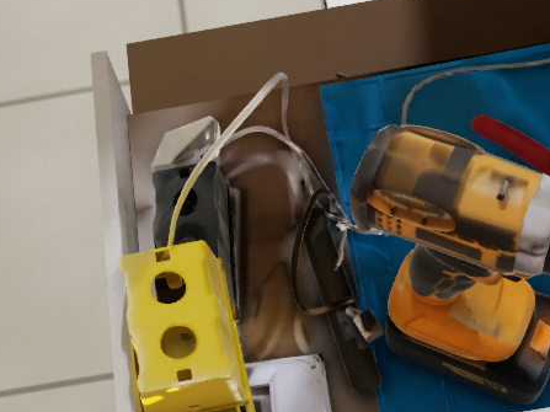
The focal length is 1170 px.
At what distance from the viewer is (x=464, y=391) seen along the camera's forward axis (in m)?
0.82

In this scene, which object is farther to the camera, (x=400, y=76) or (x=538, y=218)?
(x=400, y=76)

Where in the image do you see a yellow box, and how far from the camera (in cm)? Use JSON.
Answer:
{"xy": [176, 401], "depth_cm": 76.0}

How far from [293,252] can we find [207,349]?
135 mm

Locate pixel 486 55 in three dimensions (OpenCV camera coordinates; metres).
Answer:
(0.170, -0.120, 0.944)

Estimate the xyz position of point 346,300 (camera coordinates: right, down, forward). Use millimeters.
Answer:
(51, 67, 835)

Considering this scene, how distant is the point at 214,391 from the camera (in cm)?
75.7

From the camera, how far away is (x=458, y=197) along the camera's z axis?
2.114 feet

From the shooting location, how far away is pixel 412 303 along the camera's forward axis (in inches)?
30.86

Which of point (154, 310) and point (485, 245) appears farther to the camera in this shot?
point (154, 310)

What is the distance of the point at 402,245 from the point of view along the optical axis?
2.870 feet

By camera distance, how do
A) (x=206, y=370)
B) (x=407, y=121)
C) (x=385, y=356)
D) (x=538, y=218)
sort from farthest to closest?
(x=407, y=121), (x=385, y=356), (x=206, y=370), (x=538, y=218)

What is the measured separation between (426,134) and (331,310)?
0.21 meters

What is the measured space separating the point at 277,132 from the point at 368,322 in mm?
184

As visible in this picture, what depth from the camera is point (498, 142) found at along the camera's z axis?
896 mm

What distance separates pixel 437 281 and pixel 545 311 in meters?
0.10

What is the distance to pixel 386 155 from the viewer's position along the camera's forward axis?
2.167 ft

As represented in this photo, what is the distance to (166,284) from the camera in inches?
32.40
